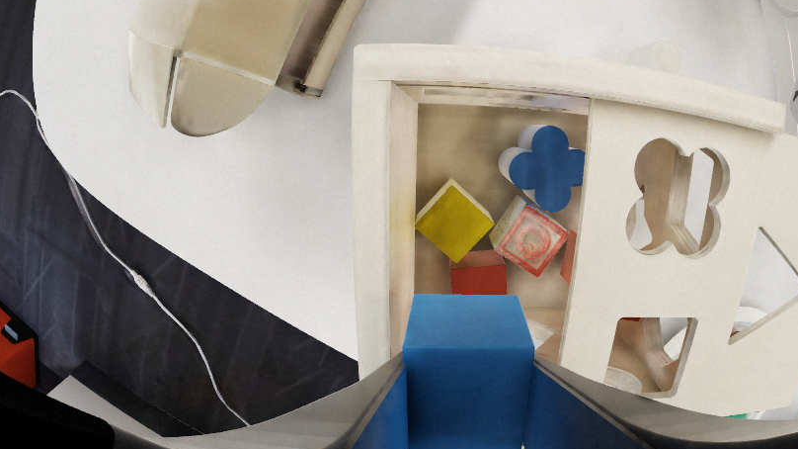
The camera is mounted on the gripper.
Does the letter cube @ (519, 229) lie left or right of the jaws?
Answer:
Right
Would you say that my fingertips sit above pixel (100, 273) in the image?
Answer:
No
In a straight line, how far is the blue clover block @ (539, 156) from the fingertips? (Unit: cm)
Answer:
Approx. 12.2 cm
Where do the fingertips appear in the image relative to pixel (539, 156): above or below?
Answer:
Below
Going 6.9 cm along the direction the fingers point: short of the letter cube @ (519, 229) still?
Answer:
Yes
